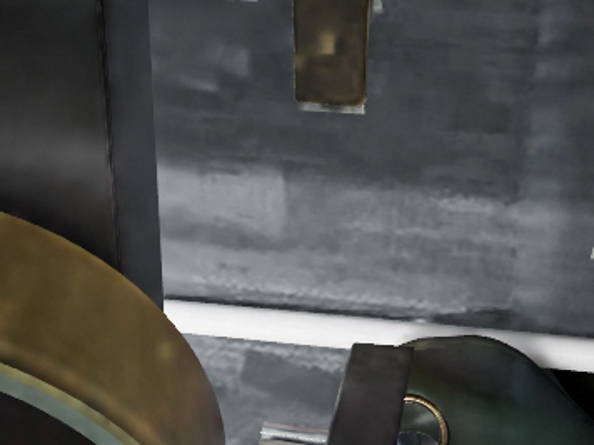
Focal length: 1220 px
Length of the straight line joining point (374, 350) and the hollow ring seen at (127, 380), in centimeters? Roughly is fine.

~28 centimeters.

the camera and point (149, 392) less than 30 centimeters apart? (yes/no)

Yes.

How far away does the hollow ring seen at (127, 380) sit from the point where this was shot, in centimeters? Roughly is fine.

~13 centimeters.

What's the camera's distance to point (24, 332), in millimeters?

~120 millimeters.

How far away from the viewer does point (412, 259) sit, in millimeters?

~1146 millimeters.

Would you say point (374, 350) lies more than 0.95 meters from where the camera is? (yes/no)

No.

